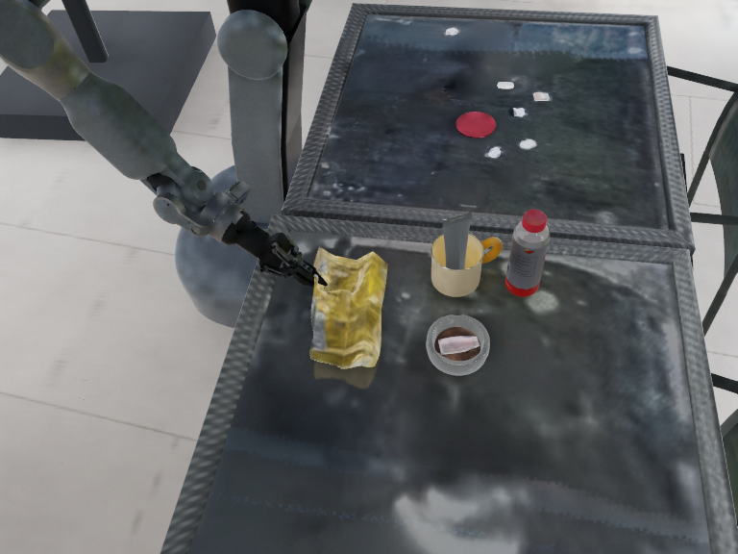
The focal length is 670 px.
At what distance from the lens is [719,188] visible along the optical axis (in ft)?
5.71

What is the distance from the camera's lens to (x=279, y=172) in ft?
5.44

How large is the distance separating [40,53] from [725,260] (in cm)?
149.4

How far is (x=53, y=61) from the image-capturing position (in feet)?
3.23

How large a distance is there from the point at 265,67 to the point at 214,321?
848mm

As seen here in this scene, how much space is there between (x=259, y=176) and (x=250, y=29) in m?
0.44

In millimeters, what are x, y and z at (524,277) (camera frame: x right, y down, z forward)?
(268, 1, 1152)

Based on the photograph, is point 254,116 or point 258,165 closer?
point 254,116

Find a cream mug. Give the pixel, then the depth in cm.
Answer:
(452, 288), 118.6 cm

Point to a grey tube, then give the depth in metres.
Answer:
(455, 235), 1.132 metres

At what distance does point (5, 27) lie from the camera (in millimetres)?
941

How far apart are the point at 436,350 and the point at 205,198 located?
480 mm

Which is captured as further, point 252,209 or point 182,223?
point 252,209

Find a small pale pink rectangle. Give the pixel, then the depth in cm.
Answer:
[455,347], 112.4 cm

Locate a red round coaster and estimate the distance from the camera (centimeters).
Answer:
[470, 123], 151.5 centimeters

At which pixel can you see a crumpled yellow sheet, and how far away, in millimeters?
(356, 306), 1180 millimeters

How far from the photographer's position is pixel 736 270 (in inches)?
58.52

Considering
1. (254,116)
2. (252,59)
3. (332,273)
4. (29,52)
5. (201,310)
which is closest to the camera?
(29,52)

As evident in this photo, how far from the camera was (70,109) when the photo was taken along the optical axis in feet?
3.46

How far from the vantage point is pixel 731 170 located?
165.8 centimetres

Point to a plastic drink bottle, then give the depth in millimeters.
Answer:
[521,268], 1139 millimeters

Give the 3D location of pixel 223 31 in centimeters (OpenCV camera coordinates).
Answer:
(-28.9, -48.8, 132.9)

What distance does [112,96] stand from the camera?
105.6 centimetres
